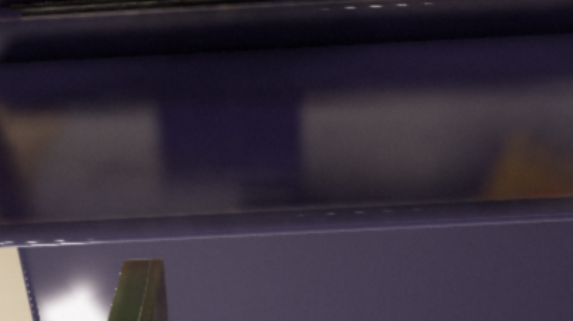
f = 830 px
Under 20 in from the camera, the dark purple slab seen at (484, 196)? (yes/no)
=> yes
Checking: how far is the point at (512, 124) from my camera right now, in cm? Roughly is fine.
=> 34 cm
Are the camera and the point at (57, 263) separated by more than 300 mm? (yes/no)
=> yes
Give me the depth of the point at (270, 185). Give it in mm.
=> 286 mm
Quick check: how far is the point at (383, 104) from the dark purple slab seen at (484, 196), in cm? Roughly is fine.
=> 11 cm
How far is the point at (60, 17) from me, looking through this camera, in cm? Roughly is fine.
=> 49 cm
